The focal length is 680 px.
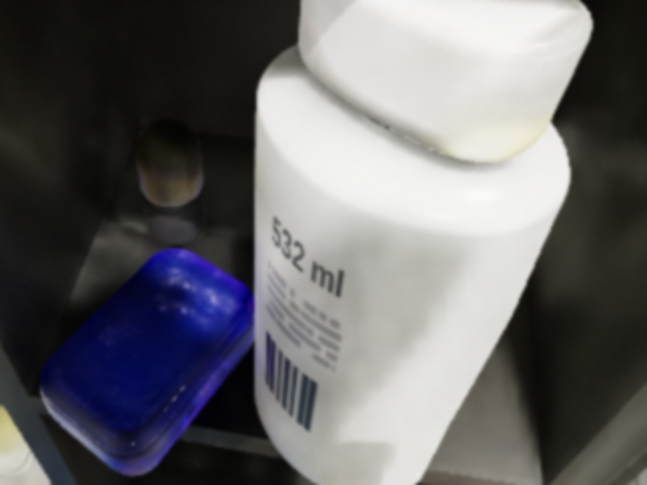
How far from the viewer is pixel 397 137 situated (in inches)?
6.67

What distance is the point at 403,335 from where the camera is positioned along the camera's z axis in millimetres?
194

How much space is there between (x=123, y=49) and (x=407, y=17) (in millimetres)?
281

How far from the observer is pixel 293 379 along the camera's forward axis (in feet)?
0.801

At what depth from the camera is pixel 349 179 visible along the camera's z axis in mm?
164

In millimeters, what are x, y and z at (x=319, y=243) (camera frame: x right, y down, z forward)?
(-2, 0, 181)

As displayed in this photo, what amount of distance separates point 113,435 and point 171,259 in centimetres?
9.3

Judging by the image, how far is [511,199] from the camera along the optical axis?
163mm

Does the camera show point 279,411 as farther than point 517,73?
Yes

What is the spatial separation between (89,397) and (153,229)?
4.54 inches

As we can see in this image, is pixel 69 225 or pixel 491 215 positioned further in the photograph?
pixel 69 225

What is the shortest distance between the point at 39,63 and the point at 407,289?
192 millimetres

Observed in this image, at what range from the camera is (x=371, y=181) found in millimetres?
163

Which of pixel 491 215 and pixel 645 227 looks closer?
pixel 491 215

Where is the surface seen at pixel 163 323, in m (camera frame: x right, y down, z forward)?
(-0.074, 0.038, 0.307)

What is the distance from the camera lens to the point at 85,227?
35.6 cm

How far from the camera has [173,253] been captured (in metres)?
0.332
